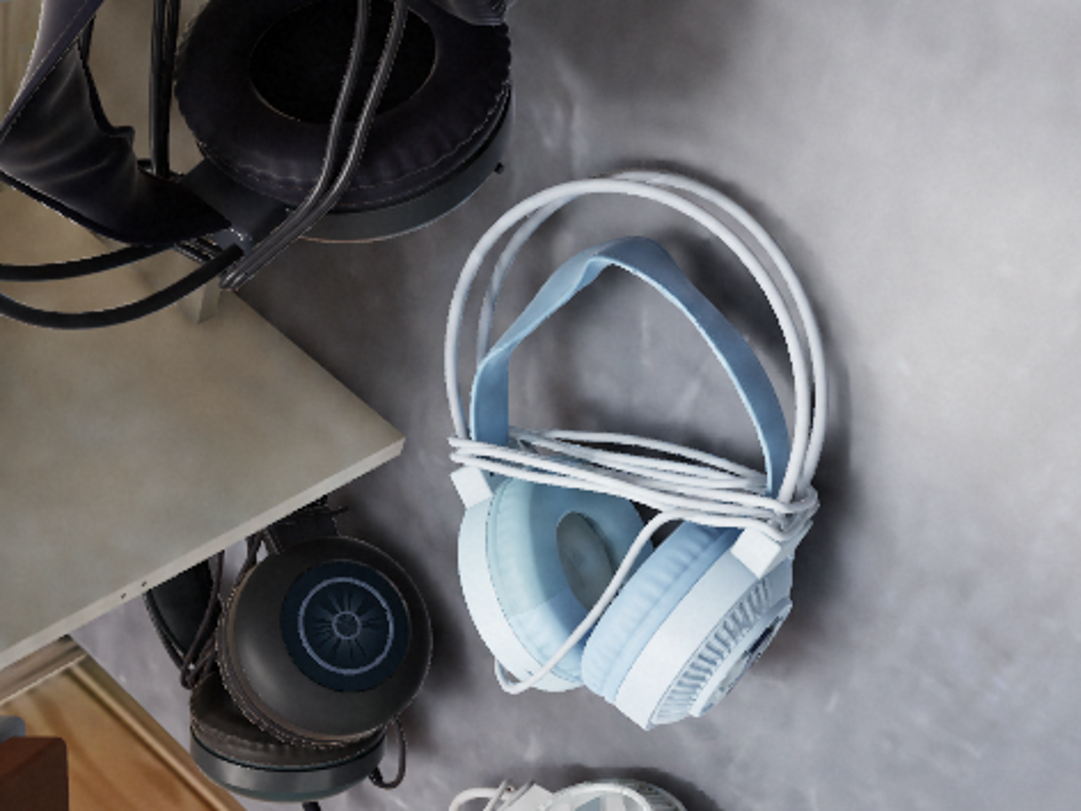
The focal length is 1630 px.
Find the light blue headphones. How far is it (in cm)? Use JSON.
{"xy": [589, 564], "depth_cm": 73.0}
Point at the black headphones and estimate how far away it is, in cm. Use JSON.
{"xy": [269, 656], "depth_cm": 80.5}
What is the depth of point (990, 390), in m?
0.621
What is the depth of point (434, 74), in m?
0.514
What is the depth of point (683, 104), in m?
0.655
